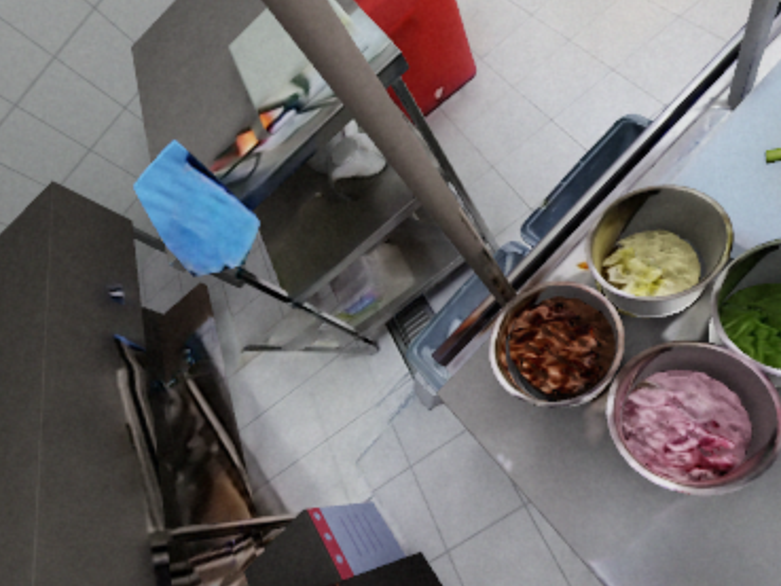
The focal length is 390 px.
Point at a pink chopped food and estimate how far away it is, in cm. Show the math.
Pixel: (699, 415)
Endpoints: (687, 370), (687, 479)
Apparent span = 479 - 370 = 109 px
True span: about 10.1 cm
Distance = focal length * true span / apparent span = 390 * 10.1 / 109 = 36.1 cm
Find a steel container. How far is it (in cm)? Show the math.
Pixel: (714, 227)
Endpoints: (613, 200), (702, 289)
Apparent span = sqrt((702 - 613)^2 + (289 - 200)^2) = 126 px
True span: about 13.0 cm
Distance = focal length * true span / apparent span = 390 * 13.0 / 126 = 40.2 cm
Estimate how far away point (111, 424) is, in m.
1.107
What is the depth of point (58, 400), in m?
1.030
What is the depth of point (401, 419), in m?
1.507
